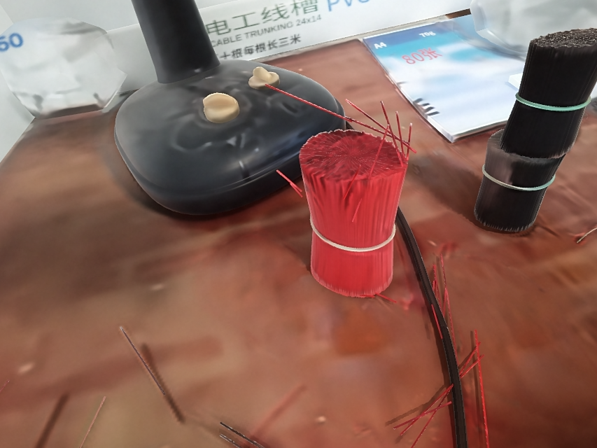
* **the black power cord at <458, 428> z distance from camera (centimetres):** 15.3
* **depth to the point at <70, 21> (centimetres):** 46.2
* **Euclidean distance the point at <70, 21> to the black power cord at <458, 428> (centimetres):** 60.2
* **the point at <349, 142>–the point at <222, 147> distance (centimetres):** 13.8
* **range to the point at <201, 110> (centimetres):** 30.5
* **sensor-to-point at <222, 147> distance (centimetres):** 28.0
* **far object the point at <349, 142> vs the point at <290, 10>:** point at <290, 10>
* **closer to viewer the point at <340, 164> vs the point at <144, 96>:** point at <340, 164>
